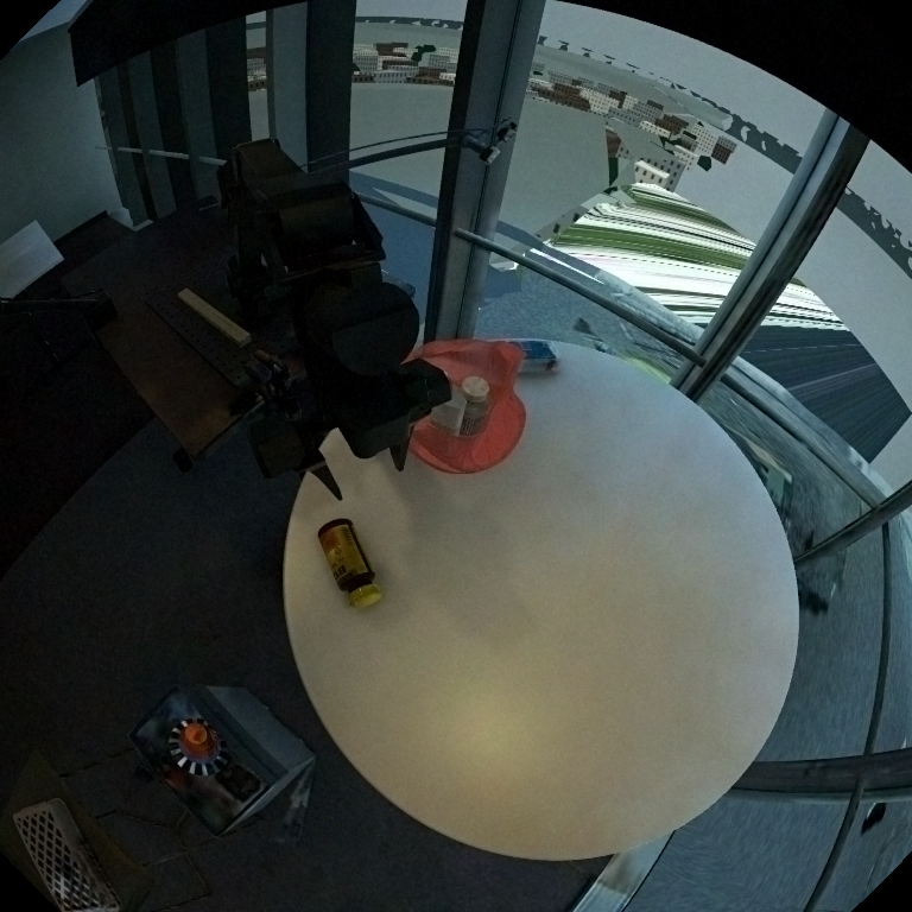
Which of the two, the container at x=233, y=753 or the brown bottle at x=348, y=552, is further from the camera?

the container

Set the gripper width for the brown bottle at x=348, y=552: how wide is it? No need to be exact.

0.05m

need distance the container at x=233, y=753 to the brown bottle at x=348, y=552
No need to be exact.

0.83m

